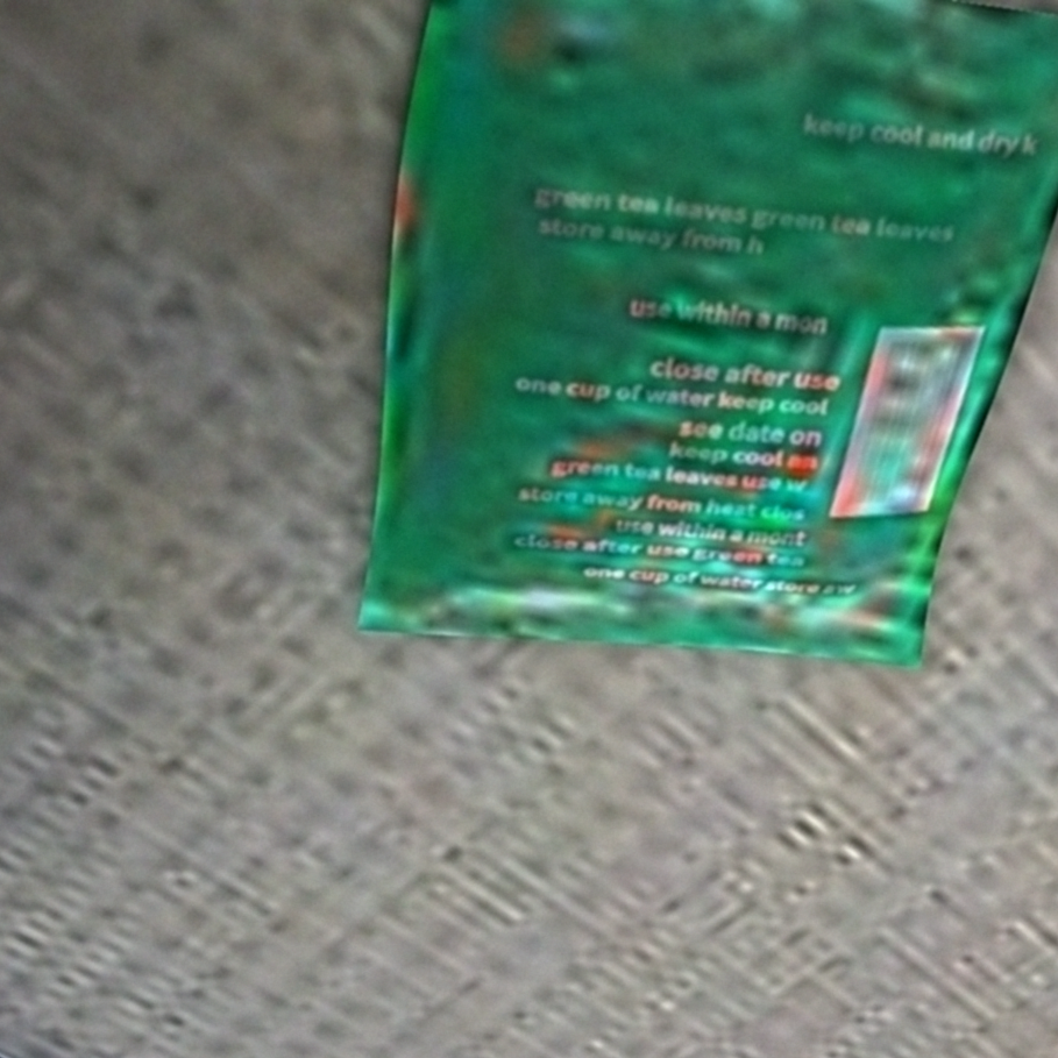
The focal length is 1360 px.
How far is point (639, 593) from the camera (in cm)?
19.8
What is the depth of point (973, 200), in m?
0.169
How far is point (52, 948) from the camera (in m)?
0.231
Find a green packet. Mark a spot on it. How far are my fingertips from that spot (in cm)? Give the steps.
Where the fingertips would meet: pixel (661, 898), depth ≈ 9.1 cm
Green packet: pixel (718, 248), depth ≈ 16.7 cm
Forward = object depth - fingertip depth = 16.7 - 9.1 = 7.6 cm
Right of the fingertips ≈ 0.5 cm
Down from the fingertips ≈ -6.1 cm
Distance = √(forward² + right² + down²) = √(7.6² + 0.5² + (-6.1)²) = 9.8 cm
